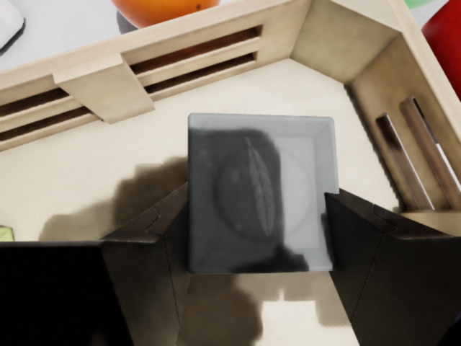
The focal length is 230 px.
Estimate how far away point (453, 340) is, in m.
0.05
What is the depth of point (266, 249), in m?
0.08
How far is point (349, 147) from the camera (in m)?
0.15
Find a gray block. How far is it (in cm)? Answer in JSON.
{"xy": [249, 219], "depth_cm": 8.2}
